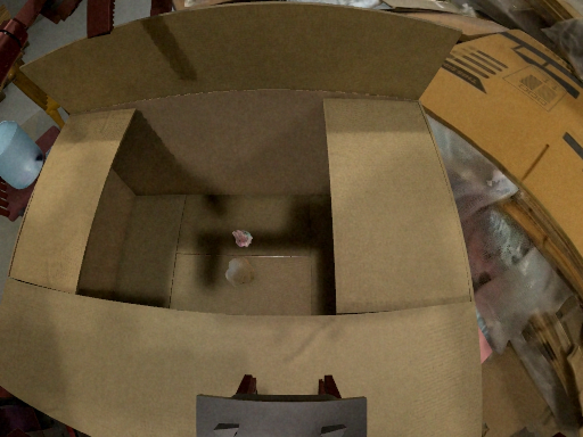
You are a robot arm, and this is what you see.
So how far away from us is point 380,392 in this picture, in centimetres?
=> 16.5cm
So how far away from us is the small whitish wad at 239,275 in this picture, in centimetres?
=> 42.4cm
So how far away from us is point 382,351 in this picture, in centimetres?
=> 18.1cm
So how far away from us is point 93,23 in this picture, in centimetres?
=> 12.2cm
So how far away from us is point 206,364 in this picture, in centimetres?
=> 17.3cm
